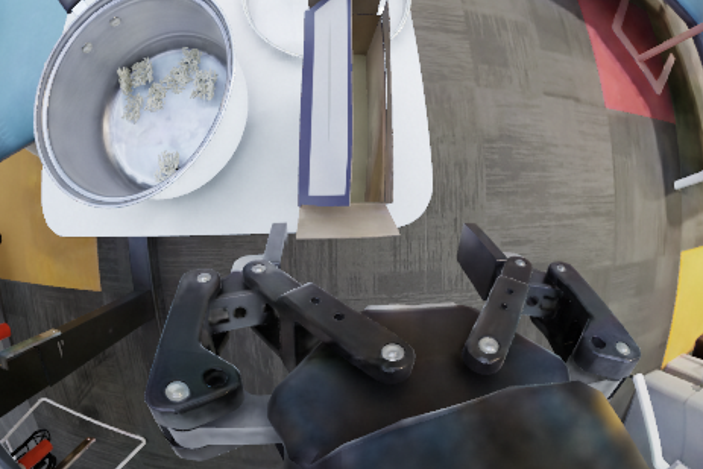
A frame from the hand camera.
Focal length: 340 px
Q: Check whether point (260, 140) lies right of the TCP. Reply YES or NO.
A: NO.
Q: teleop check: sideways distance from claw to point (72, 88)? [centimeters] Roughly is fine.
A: 24 to the left
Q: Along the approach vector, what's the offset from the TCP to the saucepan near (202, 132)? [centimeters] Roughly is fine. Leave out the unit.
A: 14
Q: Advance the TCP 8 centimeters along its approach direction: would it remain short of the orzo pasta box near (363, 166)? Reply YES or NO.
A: NO.
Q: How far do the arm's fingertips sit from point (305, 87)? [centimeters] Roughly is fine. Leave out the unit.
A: 8
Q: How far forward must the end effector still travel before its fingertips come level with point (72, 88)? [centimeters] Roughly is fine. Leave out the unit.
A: 10
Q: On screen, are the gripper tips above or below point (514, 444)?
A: Above.
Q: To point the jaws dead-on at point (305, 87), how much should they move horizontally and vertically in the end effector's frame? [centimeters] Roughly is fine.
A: 3 to the left, then 7 up
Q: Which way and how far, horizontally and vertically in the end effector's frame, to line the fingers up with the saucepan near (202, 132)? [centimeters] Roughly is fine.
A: 13 to the left, then 3 up
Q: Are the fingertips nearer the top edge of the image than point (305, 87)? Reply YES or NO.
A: NO.
